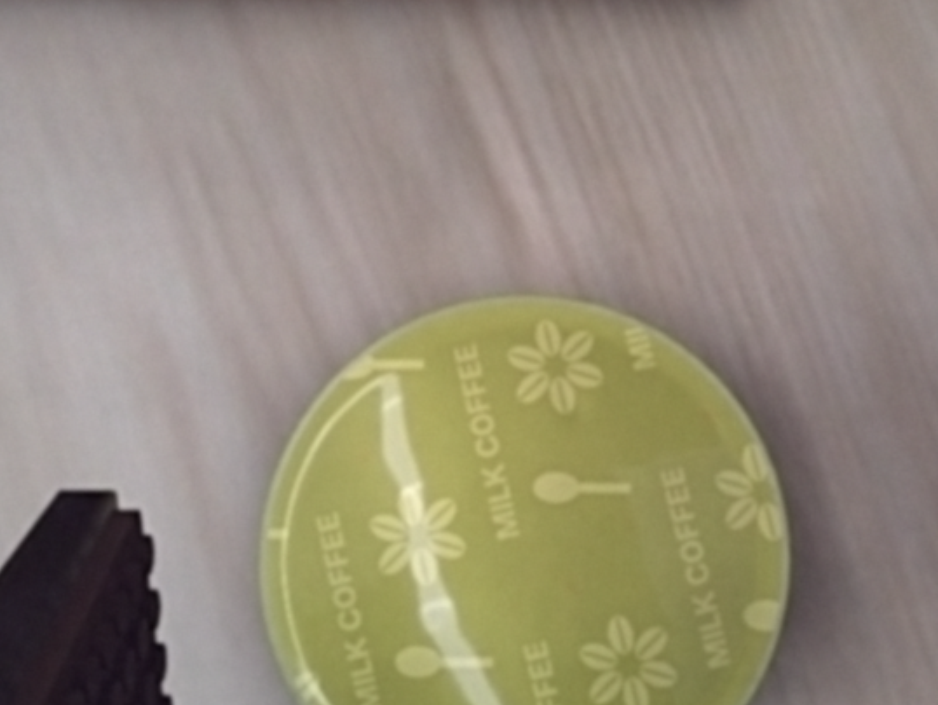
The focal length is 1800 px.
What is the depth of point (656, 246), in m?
0.222
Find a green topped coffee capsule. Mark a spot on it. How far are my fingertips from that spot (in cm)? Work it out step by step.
Where the fingertips would meet: at (599, 560), depth ≈ 14.8 cm
Green topped coffee capsule: at (448, 527), depth ≈ 18.1 cm
Ahead = object depth - fingertip depth = 18.1 - 14.8 = 3.3 cm
Right of the fingertips ≈ -1.5 cm
Down from the fingertips ≈ 0.1 cm
Distance = √(ahead² + right² + down²) = √(3.3² + (-1.5)² + 0.1²) = 3.6 cm
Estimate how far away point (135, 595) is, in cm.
13.0
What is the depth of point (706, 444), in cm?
18.4
